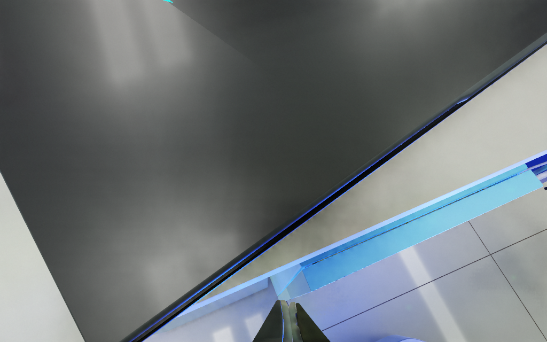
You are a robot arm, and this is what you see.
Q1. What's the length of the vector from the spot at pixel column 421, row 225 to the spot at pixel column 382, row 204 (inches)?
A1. 3.5 inches.

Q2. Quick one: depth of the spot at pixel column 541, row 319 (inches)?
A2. 32.6 inches.

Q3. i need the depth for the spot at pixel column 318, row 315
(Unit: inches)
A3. 32.4 inches.

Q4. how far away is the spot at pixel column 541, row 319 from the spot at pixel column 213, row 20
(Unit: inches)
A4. 44.4 inches.

